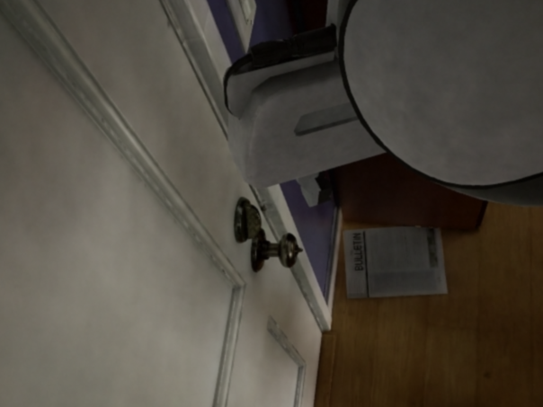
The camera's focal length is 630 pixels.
[request] Measure the light switch at (244,36) to the printed paper at (385,261), straight line. [meters] A rough figure will do.
[reply] 1.17
[request] Please verify whether the lens is less than 2 m from point (204,273). (yes/no)
[reply] yes
[request] Let me know the depth of point (32,199). [meters] A rough figure will do.
[reply] 0.41
[request] Distance of point (200,267) relative to point (32,199) in meters? A rough figure will do.
[reply] 0.36
[request] the depth at the printed paper at (385,261) in meters? A rough figure will do.
[reply] 1.85
[request] How far away does point (516,115) sit from the point where this was shot in meters? A rough figure will do.
[reply] 0.15
[request] Tell me if the light switch at (244,36) is nearer to the camera than 2 m. (yes/no)
[reply] yes
